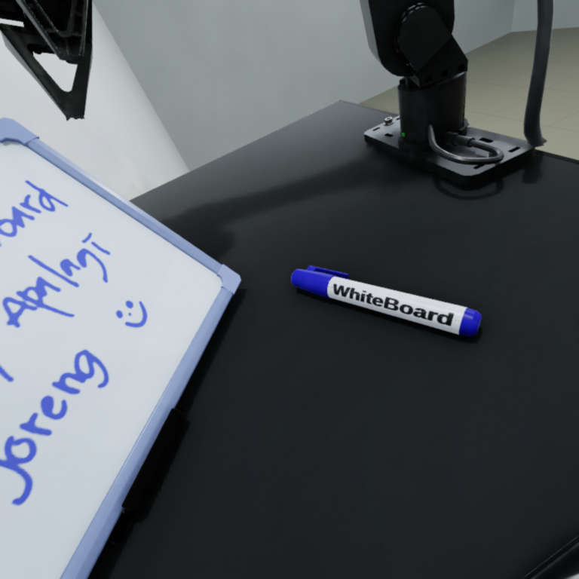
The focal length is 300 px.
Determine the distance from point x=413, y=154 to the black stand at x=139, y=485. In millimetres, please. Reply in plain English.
As the crow flies, point x=413, y=154 to the black stand at x=139, y=485 is 367 mm.
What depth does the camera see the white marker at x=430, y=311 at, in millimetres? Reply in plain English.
The z-distance from the camera to the white marker at x=430, y=311 is 181 mm.
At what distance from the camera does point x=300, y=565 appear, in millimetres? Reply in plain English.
Along the camera's viewing axis, point x=300, y=565 is 131 mm out.
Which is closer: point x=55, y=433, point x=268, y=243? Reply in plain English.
Checking point x=55, y=433 against point x=268, y=243, the one with less depth is point x=55, y=433.
